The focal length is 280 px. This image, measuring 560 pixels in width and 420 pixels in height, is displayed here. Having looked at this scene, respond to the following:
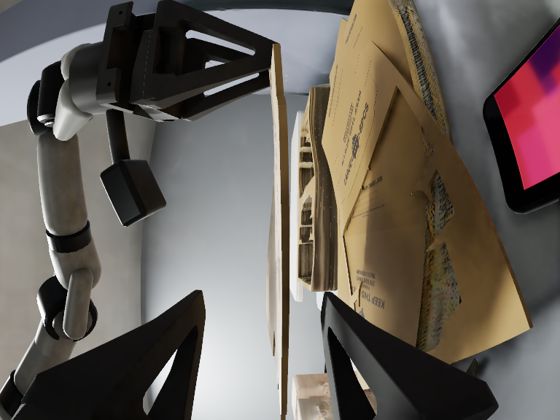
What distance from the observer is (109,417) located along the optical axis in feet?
0.113

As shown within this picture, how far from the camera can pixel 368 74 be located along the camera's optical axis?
1.035 feet

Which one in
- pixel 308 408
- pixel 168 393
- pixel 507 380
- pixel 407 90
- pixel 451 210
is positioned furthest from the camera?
pixel 308 408

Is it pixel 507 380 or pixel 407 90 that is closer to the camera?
pixel 507 380

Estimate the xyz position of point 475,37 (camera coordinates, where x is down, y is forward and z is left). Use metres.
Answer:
(-0.133, 0.148, -0.151)

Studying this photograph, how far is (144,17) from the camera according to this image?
133 mm

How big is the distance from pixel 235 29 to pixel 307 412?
6.442ft

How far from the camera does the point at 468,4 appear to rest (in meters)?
0.143

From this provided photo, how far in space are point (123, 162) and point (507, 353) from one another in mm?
280

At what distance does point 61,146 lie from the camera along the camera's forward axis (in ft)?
0.751

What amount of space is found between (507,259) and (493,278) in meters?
0.012

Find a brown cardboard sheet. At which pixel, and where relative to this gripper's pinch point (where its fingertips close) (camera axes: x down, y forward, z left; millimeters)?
(348, 128), offset (-166, 303, -115)

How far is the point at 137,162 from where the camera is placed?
0.178 meters

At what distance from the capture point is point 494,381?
12.3cm

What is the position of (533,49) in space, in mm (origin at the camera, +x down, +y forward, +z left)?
(-89, 89, -141)

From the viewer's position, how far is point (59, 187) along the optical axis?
0.790 feet

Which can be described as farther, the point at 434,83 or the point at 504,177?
the point at 434,83

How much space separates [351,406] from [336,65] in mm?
499
